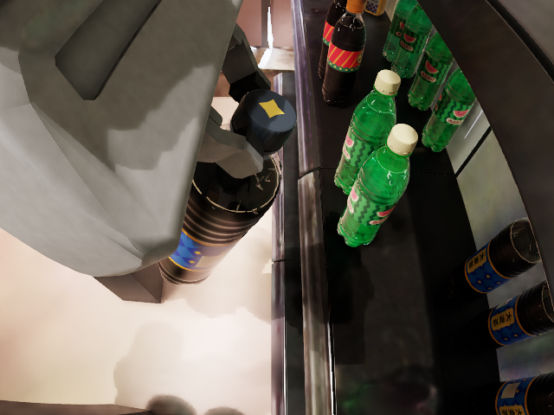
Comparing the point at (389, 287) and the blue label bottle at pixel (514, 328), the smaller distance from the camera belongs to the blue label bottle at pixel (514, 328).
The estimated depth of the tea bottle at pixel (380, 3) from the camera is 87.6 centimeters.
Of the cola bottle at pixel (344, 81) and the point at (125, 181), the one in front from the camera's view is the point at (125, 181).
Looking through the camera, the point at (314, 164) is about 61.1 centimeters away.
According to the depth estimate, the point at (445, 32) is 11.5 centimeters from the camera.
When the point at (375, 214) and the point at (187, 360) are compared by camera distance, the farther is the point at (187, 360).
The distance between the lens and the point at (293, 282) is 93.7 centimeters.
